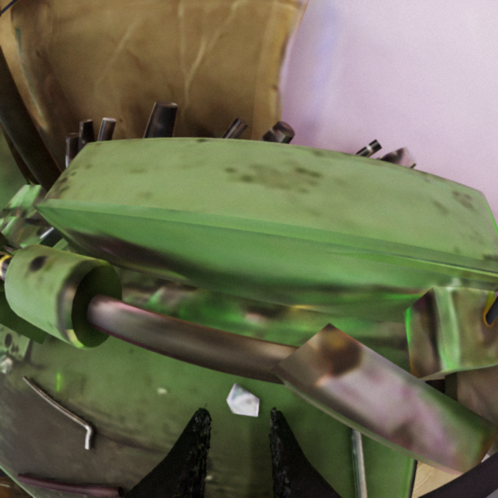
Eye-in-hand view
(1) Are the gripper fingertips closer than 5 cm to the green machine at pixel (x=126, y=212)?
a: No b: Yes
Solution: a
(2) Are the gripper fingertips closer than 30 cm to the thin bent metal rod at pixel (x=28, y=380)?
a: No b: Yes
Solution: b
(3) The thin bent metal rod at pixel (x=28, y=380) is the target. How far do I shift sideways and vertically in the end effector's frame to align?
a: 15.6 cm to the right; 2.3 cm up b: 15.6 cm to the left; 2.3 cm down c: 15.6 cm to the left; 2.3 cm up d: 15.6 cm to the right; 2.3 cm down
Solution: b
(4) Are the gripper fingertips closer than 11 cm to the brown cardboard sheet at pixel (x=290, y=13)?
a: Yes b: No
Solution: b
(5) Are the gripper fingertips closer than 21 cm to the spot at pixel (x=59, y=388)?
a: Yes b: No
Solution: a
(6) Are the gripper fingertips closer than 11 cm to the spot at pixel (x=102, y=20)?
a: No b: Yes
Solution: a
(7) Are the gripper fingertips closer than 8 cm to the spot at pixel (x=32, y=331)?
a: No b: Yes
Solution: a
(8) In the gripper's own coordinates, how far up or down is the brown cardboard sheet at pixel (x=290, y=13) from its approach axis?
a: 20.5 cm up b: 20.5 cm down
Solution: a
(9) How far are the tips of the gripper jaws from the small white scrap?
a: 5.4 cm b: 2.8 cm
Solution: b
